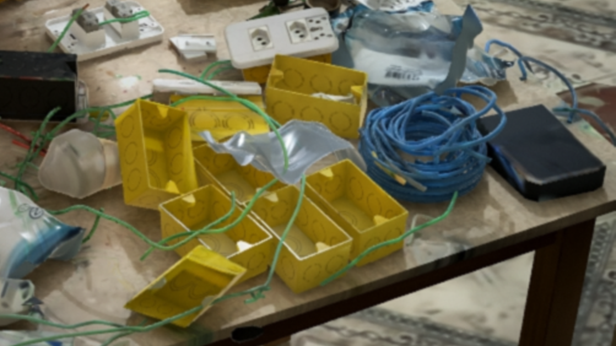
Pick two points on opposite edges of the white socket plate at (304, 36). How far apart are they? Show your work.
Actual size ≈ 12.5 cm
Opposite edges: (227, 48), (333, 28)
Size in the image = sqrt((333 - 227)^2 + (48 - 28)^2) = 108 px
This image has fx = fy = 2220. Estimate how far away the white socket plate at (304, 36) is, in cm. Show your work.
Distance from the camera = focal length * actual size / size in the image = 2220 * 12.5 / 108 = 256.9 cm
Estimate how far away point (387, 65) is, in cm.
251.0
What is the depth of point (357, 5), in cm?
257.3
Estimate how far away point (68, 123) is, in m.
2.474
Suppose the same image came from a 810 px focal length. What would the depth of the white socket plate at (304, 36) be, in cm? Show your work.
Distance from the camera = focal length * actual size / size in the image = 810 * 12.5 / 108 = 93.8 cm
